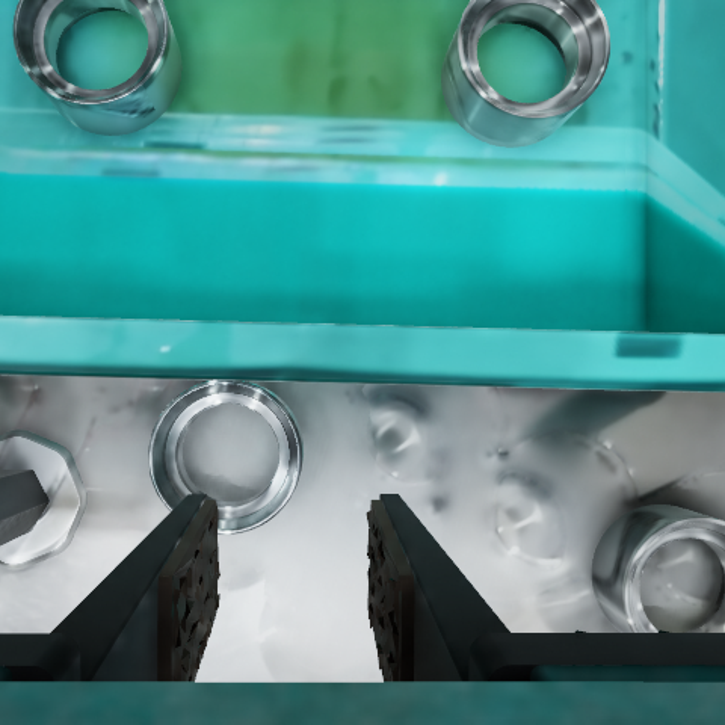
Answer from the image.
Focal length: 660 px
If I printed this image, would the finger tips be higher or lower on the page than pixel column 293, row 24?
In the image, the finger tips appear lower than pixel column 293, row 24.
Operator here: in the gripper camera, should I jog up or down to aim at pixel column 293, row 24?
For the jaws to point directly at pixel column 293, row 24, the camera frame direction is up.
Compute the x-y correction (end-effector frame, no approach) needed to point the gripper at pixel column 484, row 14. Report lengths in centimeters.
Aligning the claw with pixel column 484, row 14 in the gripper frame takes 9.0 cm right and 20.4 cm up.
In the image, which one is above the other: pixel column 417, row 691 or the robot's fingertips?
The robot's fingertips appear above pixel column 417, row 691 in the image.
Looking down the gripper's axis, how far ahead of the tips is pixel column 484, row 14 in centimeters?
For the fingertips to be even with pixel column 484, row 14, the arm must advance 19.8 cm.
